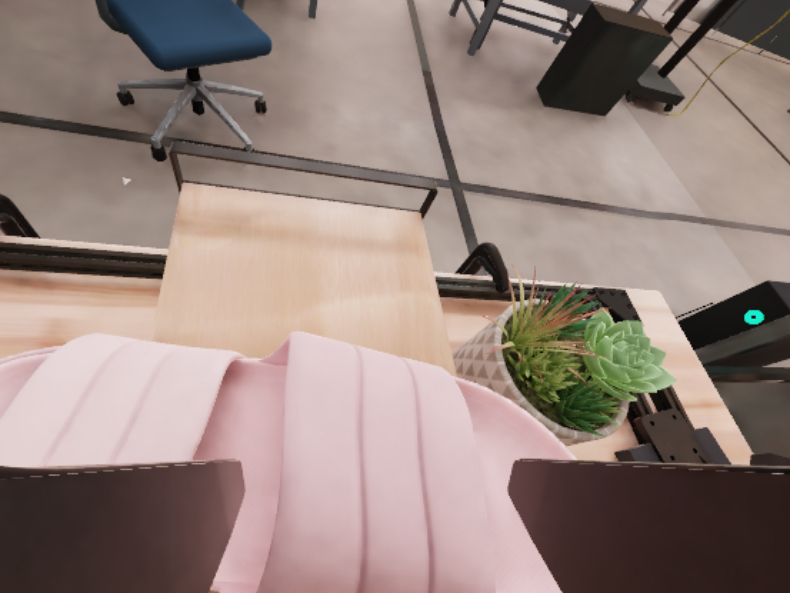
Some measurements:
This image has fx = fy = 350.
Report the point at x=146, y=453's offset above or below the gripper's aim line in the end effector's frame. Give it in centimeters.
down 1.4 centimeters
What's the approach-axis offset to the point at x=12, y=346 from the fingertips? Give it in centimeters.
21.6 centimeters
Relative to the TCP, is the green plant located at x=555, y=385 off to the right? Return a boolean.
true
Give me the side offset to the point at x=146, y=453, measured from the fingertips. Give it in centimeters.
left 7.9 centimeters
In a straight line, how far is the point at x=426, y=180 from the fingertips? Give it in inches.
9.9 inches
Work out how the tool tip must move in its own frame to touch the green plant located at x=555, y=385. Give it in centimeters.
right 14.9 centimeters, down 6.9 centimeters and forward 15.6 centimeters
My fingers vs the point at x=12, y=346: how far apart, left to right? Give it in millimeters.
left 316 millimeters
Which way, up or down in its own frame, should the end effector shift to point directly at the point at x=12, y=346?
down
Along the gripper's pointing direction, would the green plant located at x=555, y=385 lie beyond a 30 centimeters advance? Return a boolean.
false
